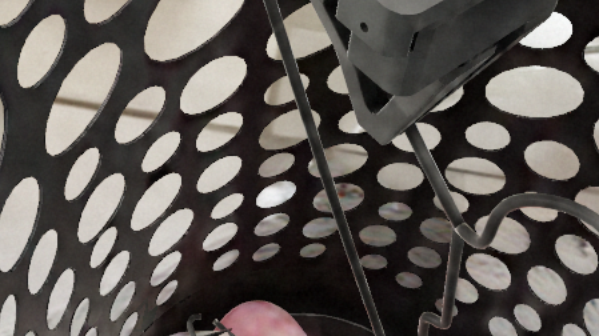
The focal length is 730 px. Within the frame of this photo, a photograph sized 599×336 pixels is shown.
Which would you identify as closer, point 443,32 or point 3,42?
point 443,32

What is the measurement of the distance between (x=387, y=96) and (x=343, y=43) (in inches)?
1.10

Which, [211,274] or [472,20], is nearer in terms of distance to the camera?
[472,20]

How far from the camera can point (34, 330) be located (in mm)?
398

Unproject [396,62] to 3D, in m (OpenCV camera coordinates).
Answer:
(0.023, -0.025, 0.169)

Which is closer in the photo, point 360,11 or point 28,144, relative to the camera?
point 360,11

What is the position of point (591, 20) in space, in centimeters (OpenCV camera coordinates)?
(15.1, -7.7, 36.6)

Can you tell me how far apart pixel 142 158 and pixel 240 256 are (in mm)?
156

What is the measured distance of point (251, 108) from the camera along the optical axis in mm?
452

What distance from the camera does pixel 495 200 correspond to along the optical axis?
1.542ft

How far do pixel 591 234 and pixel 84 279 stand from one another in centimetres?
30.0

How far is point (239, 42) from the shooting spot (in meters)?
0.411

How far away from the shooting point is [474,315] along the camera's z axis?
532 millimetres

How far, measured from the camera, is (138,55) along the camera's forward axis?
1.245 ft

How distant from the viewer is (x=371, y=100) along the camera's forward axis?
0.255 meters

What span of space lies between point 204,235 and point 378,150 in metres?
0.137

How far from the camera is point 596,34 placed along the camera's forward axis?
1.207 ft
